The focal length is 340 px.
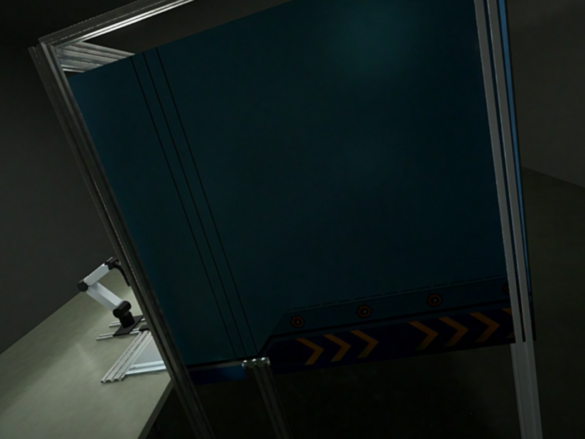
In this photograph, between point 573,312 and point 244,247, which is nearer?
point 244,247

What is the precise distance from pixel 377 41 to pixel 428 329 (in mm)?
772

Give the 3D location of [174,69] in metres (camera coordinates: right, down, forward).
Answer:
(-0.294, -0.374, 0.828)

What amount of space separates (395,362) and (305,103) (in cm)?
164.0

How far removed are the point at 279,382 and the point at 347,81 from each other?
177.8 cm

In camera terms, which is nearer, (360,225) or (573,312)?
(360,225)

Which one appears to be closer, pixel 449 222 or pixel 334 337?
pixel 449 222

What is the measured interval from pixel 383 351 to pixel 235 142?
733mm

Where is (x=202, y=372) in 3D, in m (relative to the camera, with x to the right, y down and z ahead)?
(-0.292, 0.495, 1.123)

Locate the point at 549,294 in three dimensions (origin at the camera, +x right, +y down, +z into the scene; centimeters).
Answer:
(155.0, 45.3, 212.0)

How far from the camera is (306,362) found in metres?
1.067

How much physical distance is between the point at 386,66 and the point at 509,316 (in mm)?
737

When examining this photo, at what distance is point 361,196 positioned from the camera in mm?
884

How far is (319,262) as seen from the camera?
95.6 centimetres

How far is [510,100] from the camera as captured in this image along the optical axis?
0.778 m

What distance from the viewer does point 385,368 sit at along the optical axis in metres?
1.917

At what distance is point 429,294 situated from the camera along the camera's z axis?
953 millimetres

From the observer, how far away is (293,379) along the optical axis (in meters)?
2.015

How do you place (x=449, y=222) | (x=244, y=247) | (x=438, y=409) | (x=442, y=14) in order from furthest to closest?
(x=438, y=409), (x=244, y=247), (x=449, y=222), (x=442, y=14)

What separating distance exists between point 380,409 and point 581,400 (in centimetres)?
82.5

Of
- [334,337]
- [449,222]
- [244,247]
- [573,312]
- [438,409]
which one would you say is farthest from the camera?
[573,312]

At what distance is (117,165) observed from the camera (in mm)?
924

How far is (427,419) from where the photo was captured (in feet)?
5.202
